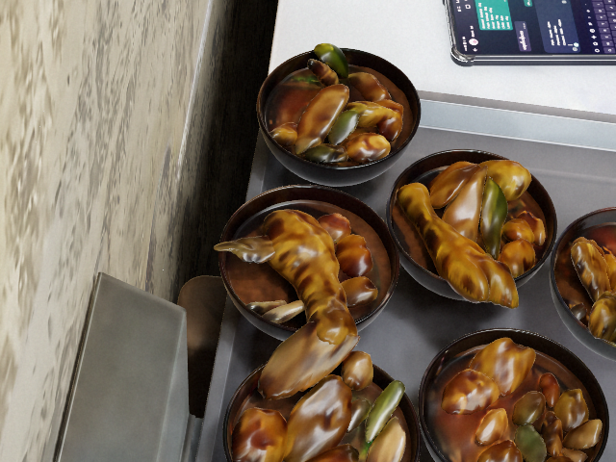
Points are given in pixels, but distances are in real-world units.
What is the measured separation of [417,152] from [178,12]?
0.19 metres

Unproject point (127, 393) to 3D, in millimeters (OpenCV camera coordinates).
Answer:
(-89, 80, 666)

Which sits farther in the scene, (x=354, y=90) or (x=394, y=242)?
(x=354, y=90)

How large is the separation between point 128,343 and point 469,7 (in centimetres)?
44.4

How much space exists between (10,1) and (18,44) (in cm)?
2.2

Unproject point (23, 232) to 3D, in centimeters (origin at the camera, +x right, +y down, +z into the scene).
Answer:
(-11.1, 0.1, 52.5)

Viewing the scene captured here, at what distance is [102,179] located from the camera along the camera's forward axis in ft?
2.26

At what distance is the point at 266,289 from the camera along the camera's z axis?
0.80 m

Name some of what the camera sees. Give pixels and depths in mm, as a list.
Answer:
- stainless steel backsplash [138, 364]: 678 mm
- glossy brown meat [465, 257]: 789 mm

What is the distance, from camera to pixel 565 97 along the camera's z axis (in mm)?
966

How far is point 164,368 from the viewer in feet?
2.26

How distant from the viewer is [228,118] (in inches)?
55.83

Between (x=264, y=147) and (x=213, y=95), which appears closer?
(x=264, y=147)

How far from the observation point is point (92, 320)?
2.199ft

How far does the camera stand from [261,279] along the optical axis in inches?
31.74

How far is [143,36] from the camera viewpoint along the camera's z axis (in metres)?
0.78

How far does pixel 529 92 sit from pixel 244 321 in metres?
0.29

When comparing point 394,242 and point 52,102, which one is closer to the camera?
point 52,102
